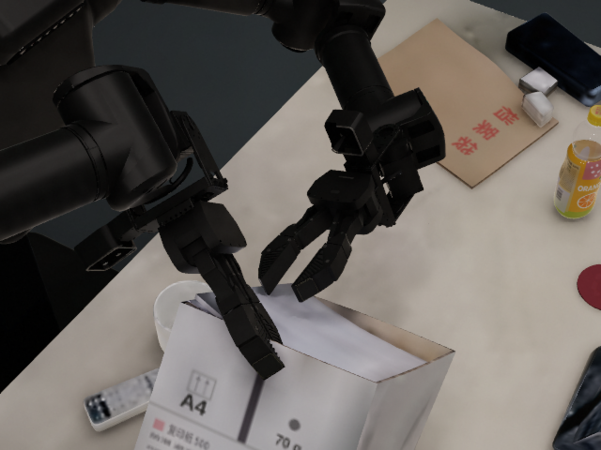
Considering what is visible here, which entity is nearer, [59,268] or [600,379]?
[600,379]

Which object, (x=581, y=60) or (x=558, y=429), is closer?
(x=558, y=429)

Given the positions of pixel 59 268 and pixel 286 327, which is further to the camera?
pixel 59 268

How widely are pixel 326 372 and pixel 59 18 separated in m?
0.503

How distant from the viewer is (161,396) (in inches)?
41.62

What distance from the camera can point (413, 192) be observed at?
1.322 m

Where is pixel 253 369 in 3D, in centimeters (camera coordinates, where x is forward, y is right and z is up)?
(102.1, -4.8, -14.6)

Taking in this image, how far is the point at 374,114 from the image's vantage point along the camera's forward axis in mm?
1360

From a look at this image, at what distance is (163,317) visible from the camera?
148.4cm

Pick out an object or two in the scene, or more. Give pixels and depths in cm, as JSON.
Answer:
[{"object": "bottle", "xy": [575, 191], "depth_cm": 157.6}, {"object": "small silvery-white block", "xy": [543, 79], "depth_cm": 183.0}, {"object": "white remote control", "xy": [133, 392], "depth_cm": 140.7}, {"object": "black elongated box", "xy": [550, 51], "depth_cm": 185.1}]

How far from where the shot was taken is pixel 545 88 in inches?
71.39

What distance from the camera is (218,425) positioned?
40.74 inches

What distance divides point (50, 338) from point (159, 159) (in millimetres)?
1080

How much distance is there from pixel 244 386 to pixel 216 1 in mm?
651

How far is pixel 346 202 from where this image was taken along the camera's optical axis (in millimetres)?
1218

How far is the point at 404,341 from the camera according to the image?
51.41 inches

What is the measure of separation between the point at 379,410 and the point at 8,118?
58.0 centimetres

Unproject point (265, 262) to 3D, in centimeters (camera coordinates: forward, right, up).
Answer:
(120.8, -4.2, -4.5)
